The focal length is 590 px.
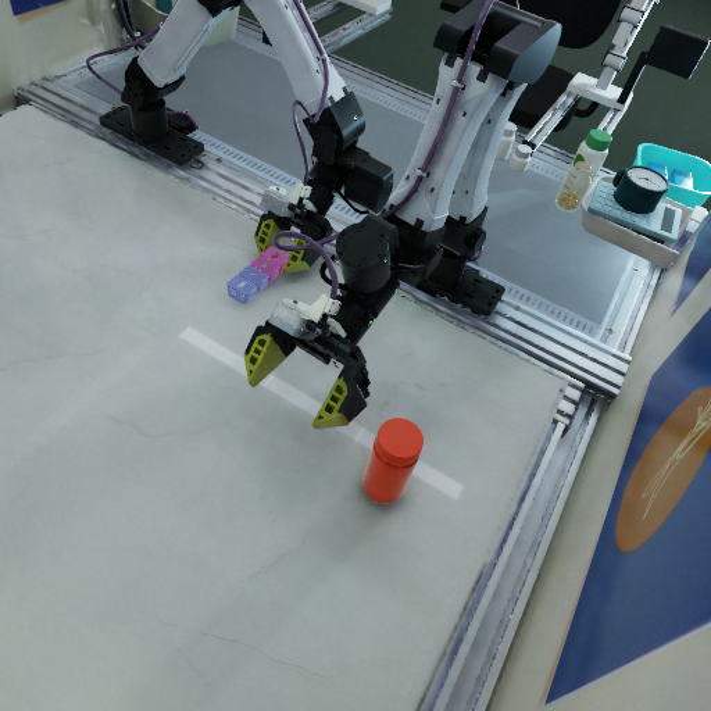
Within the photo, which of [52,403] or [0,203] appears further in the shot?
[0,203]

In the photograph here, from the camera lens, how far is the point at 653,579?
403 mm

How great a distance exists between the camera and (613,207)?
42.30 inches

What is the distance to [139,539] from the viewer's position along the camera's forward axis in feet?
2.12

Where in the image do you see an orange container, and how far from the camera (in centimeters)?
(396, 435), 64.4 centimeters

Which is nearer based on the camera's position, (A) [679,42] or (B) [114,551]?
(B) [114,551]

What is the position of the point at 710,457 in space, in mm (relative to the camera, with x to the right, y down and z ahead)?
(252, 72, 421)

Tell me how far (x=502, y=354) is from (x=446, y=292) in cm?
13.1

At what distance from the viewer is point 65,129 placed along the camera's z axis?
1.11m

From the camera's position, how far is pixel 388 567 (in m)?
0.67

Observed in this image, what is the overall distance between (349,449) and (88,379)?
1.145 ft

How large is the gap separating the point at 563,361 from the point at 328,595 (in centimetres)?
50.7

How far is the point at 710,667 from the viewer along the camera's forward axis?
285 mm

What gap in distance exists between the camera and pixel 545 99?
215.1 centimetres

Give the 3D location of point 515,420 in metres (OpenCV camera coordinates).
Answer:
(0.222, 0.090, 0.823)

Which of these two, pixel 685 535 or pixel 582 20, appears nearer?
pixel 685 535

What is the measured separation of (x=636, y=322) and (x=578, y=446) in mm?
264

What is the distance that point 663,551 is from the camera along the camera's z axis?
1.352 ft

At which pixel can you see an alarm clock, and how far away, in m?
(646, 193), 1.035 m

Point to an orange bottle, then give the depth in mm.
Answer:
[386,477], 660 mm
